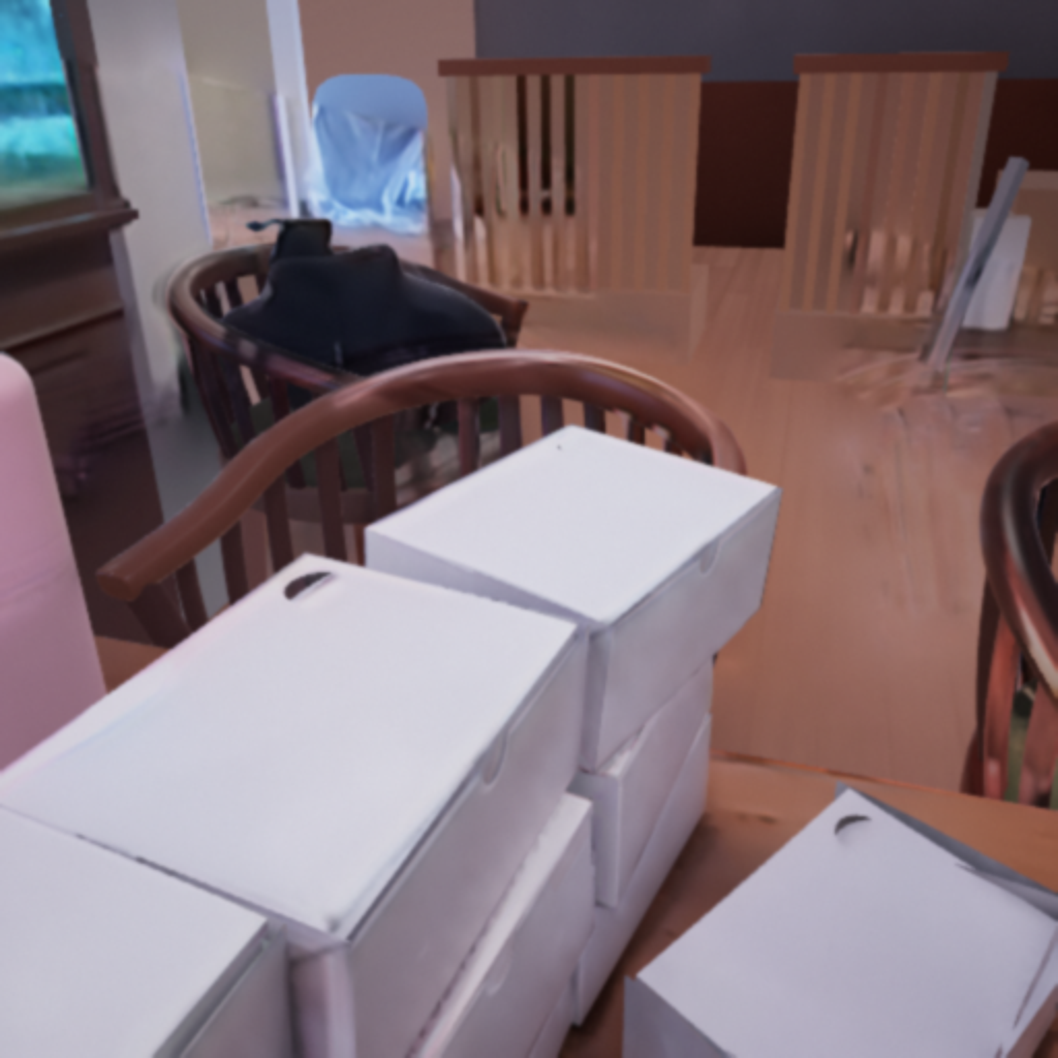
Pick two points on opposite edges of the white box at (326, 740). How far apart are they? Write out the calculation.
True size ≈ 13.7 cm
Edges: (198, 630), (503, 892)
Size in pixels = sqrt((503 - 198)^2 + (892 - 630)^2) = 402 px
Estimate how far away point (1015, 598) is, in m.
0.871
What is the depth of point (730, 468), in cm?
104.6
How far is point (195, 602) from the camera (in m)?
1.119
